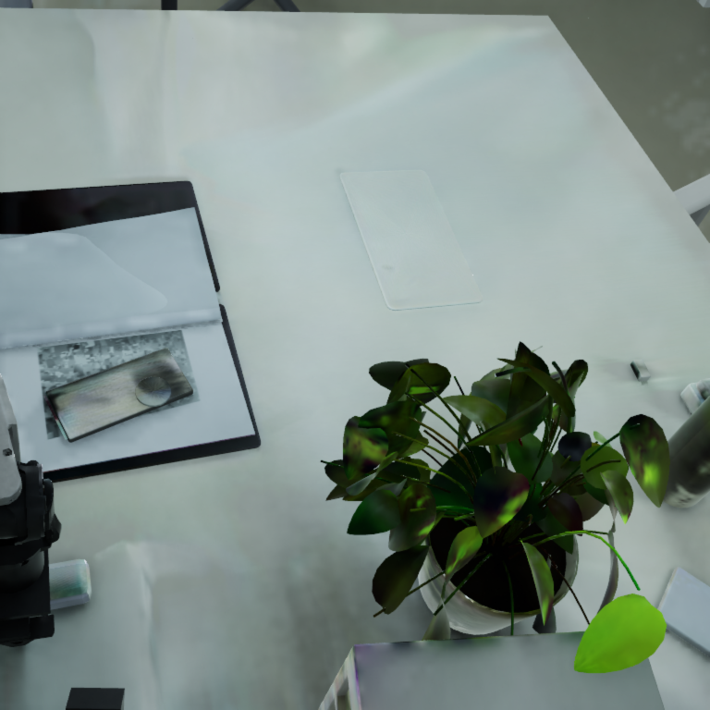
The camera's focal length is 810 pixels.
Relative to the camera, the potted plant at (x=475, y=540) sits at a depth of seventy-two centimetres.
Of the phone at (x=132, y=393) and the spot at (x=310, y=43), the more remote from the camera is the spot at (x=310, y=43).
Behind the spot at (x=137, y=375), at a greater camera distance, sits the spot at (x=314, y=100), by forty-four centimetres.
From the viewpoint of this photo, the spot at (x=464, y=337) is one hundred eighteen centimetres away.
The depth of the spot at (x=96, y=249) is one hundred twelve centimetres.
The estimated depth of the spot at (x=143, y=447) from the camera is ninety-seven centimetres.
